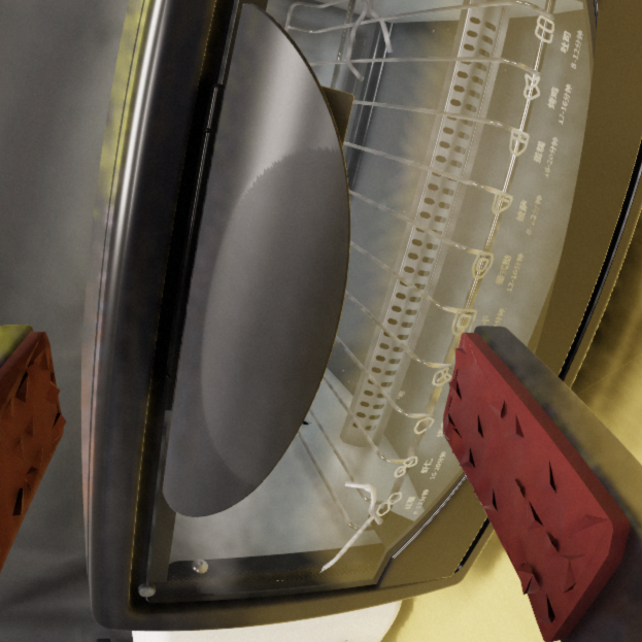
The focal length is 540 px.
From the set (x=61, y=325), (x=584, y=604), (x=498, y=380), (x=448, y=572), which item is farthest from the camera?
(x=61, y=325)

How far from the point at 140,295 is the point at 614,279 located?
6.61 inches

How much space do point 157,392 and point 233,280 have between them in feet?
0.188

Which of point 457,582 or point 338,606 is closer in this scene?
point 338,606

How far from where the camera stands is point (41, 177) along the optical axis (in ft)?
1.589

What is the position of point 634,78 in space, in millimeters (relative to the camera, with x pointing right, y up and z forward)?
(108, 83, 150)

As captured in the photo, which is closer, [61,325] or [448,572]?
[448,572]

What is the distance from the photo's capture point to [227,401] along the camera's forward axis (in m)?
0.106

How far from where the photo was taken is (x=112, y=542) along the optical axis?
0.148m

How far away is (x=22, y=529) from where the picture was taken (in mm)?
623

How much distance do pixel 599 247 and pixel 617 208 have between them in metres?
0.016

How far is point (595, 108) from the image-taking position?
0.149m

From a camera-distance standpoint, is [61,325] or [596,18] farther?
[61,325]

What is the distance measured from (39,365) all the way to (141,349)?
6.4cm

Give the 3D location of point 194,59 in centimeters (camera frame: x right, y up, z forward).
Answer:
(-2.5, 5.6, 10.3)

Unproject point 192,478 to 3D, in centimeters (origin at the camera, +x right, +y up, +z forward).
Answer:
(-2.9, -3.6, 11.6)

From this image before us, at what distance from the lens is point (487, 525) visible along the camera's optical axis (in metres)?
0.223

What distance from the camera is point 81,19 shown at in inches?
17.02

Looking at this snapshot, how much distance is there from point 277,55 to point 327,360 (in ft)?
0.184

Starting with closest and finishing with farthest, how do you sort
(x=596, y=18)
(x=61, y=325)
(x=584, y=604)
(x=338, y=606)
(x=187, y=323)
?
(x=584, y=604) < (x=187, y=323) < (x=596, y=18) < (x=338, y=606) < (x=61, y=325)

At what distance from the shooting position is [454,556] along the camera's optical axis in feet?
0.736

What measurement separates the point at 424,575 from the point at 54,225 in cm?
47.8

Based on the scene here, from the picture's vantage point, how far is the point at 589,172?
0.520 ft
